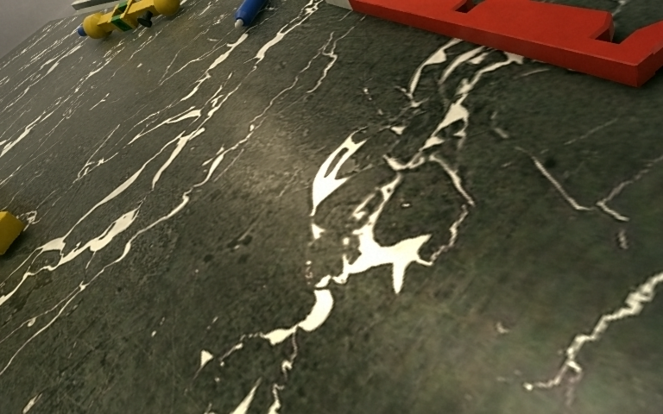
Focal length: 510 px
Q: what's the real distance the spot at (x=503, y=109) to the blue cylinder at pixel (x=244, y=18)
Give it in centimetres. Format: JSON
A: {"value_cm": 18.0}
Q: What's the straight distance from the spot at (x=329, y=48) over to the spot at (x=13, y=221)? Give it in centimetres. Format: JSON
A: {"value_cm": 15.1}
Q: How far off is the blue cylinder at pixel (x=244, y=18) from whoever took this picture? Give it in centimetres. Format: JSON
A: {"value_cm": 26.2}
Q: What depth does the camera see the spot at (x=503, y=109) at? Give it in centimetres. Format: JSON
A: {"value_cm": 12.3}
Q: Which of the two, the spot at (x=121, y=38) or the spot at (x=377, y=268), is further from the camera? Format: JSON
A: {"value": "spot at (x=121, y=38)"}
